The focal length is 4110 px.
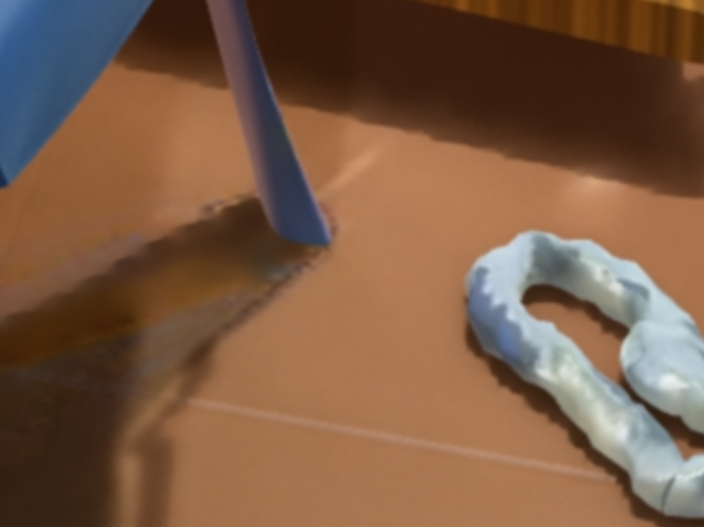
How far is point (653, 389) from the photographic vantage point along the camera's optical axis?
178.5 cm

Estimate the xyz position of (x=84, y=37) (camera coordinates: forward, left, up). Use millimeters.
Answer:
(1378, 90, 76)

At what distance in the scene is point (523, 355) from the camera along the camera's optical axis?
5.905ft

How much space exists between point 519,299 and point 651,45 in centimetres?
14.2

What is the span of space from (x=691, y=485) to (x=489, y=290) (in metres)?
0.143

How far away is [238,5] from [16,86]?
41.2 cm

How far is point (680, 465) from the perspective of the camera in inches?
68.67

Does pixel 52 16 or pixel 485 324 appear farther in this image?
pixel 485 324

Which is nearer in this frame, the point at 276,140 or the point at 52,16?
the point at 52,16

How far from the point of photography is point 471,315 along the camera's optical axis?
1.821 meters

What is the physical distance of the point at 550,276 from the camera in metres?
1.847

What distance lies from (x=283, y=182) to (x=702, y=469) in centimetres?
24.0

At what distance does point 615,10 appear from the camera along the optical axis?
188.1 centimetres

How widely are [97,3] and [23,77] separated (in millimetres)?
50

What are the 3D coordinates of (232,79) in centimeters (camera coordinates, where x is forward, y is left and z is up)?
(183.5, 5.4, 8.2)

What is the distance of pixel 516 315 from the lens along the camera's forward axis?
1810mm

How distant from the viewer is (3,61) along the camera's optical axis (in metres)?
1.340

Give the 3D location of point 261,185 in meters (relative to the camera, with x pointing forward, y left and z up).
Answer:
(1.866, 0.041, 0.036)

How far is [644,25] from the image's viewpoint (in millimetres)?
1884

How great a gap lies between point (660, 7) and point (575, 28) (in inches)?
1.92
